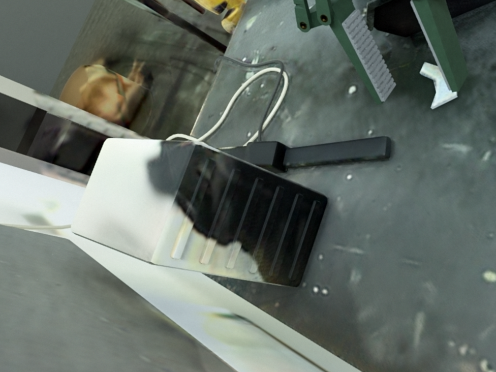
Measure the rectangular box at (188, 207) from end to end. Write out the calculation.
Real size ≈ 21.2 cm
Opposite edges: (93, 170), (309, 256)
Apparent size = √((309 − 93)² + (256 − 170)²) = 232 px
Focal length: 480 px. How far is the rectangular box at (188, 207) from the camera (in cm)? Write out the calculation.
Depth = focal length × real size ÷ apparent size = 480 × 21.2 ÷ 232 = 43.9 cm
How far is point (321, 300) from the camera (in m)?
0.446
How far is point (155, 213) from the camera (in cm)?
35.4
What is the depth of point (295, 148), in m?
0.521
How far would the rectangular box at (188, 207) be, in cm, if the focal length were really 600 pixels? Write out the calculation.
Depth = focal length × real size ÷ apparent size = 600 × 21.2 ÷ 232 = 54.8 cm
